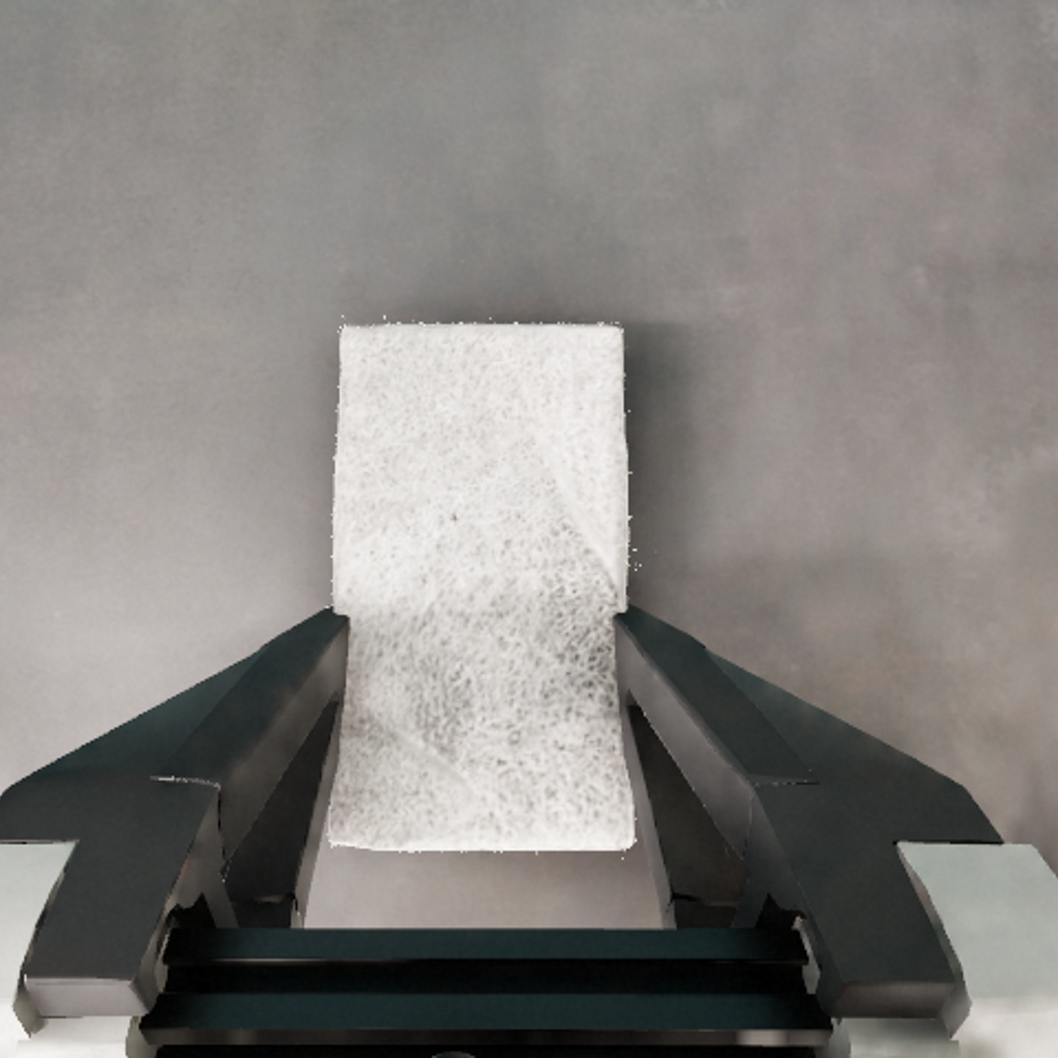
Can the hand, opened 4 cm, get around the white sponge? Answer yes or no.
No

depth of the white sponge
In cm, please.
14

